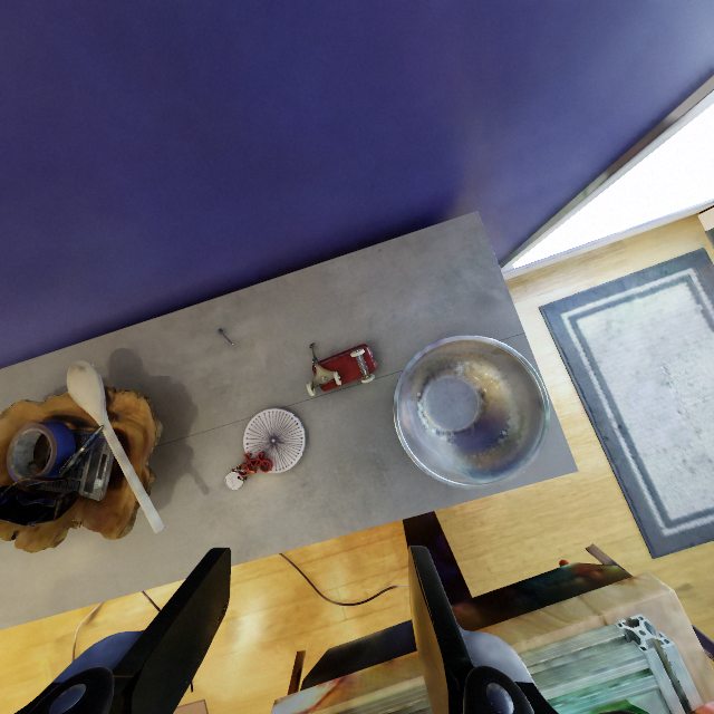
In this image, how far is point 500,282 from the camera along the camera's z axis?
399 millimetres

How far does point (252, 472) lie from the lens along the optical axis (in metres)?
0.388

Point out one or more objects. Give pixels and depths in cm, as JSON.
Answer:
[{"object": "white coaster", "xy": [289, 445], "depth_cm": 39.4}, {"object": "red toy trailer", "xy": [338, 365], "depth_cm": 37.8}, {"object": "steel mixing bowl", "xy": [485, 406], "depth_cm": 37.9}, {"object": "blue cylinder", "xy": [15, 466], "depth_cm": 38.4}, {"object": "wooden spoon", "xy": [89, 394], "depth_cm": 38.4}, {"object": "red trinket", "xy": [244, 469], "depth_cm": 38.9}]

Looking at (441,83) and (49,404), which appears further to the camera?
(49,404)

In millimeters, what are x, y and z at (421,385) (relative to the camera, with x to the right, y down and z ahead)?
(103, 46, 387)

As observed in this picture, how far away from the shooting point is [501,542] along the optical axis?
1050 millimetres

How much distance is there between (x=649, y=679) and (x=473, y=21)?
70.1 cm

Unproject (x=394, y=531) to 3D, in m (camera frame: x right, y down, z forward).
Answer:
(0.168, 0.785, 1.087)

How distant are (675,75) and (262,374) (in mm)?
699

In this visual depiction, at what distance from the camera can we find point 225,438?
0.412m

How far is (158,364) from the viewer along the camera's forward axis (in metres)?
0.432

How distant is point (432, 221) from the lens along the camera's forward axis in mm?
456

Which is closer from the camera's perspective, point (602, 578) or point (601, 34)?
point (601, 34)

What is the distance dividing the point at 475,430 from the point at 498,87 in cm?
41.4

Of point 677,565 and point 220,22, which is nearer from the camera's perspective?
point 220,22

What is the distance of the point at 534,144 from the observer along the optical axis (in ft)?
1.139

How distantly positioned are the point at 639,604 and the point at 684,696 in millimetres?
78

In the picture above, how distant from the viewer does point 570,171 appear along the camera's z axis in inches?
17.56
